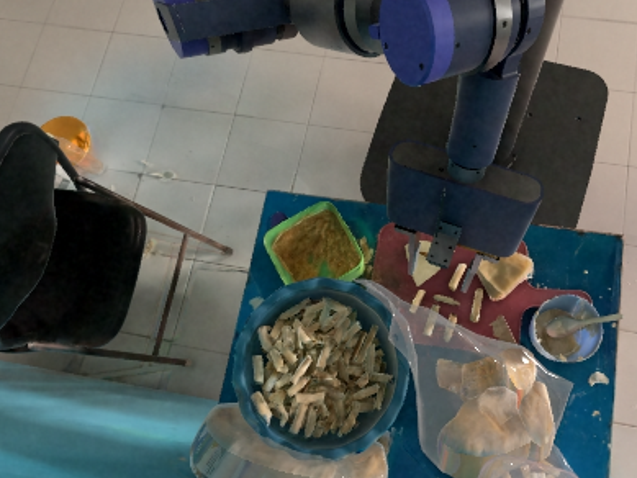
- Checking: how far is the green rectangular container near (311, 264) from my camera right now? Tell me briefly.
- Close to 70.0 centimetres.
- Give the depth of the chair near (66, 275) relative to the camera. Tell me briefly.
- 121.2 centimetres, roughly.
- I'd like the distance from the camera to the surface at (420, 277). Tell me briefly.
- The camera is 63.9 centimetres from the surface at (420, 277).
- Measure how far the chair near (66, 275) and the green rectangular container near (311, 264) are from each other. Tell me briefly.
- Roughly 79.4 centimetres in a straight line.
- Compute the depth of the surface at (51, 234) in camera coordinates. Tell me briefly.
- Somewhere near 99.4 centimetres.
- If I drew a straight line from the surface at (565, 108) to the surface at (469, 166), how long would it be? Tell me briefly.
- I'd say 88.5 centimetres.
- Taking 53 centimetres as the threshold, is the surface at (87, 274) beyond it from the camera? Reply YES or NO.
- YES
